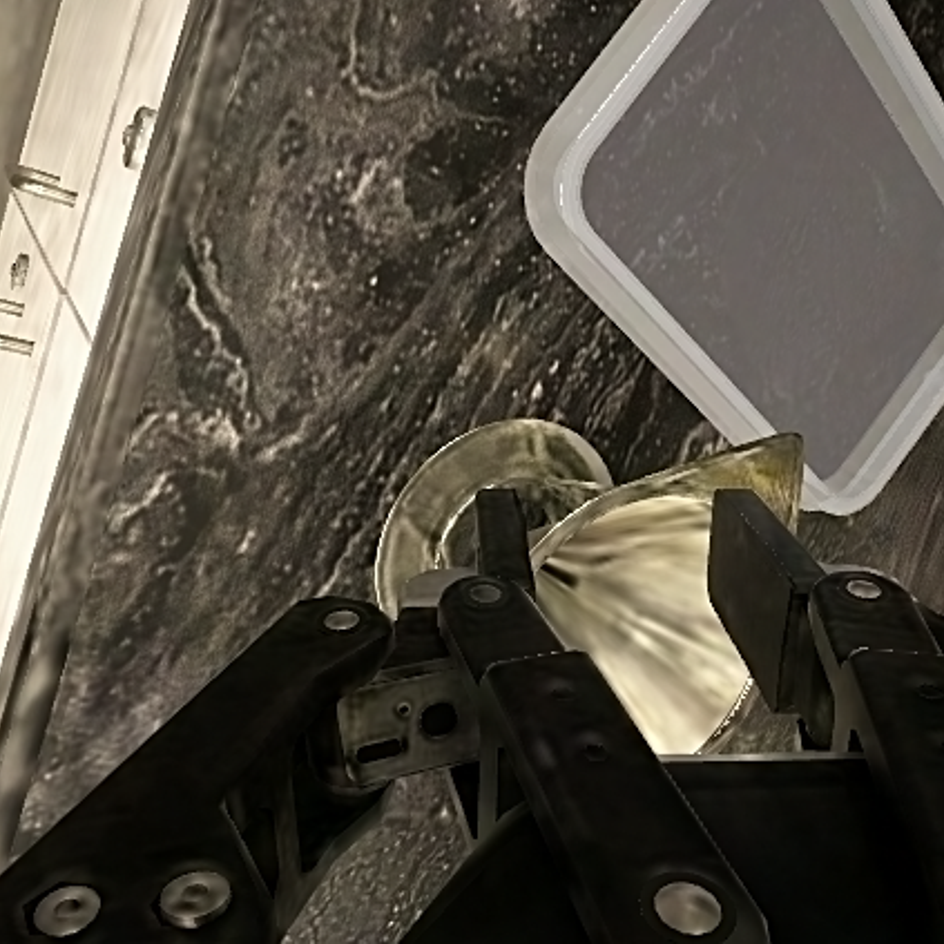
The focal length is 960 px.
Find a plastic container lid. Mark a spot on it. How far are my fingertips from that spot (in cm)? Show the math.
Where the fingertips would meet: pixel (611, 534), depth: about 17.2 cm
Plastic container lid: pixel (826, 168), depth: about 36.3 cm
Forward = object depth - fingertip depth = 36.3 - 17.2 = 19.1 cm
Right of the fingertips: about 11.1 cm
Down from the fingertips: about -11.3 cm
Distance = sqrt(forward^2 + right^2 + down^2) = sqrt(19.1^2 + 11.1^2 + (-11.3)^2) = 24.8 cm
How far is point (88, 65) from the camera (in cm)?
57.2
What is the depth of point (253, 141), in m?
0.27
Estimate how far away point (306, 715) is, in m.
0.10
